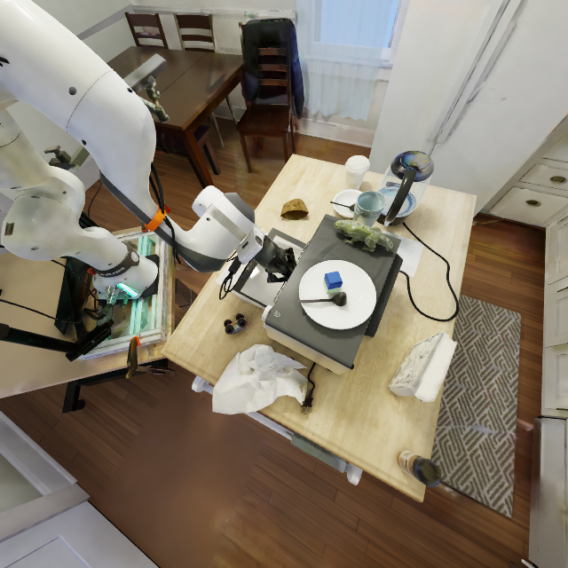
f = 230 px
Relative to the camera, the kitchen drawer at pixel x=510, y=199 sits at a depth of 165 centimetres.
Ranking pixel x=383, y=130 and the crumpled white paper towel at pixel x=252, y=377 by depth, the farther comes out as pixel x=383, y=130.
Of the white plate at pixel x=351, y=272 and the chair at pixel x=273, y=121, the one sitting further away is the chair.
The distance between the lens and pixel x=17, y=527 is 98 centimetres.
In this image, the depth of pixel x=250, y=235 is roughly 56 centimetres.
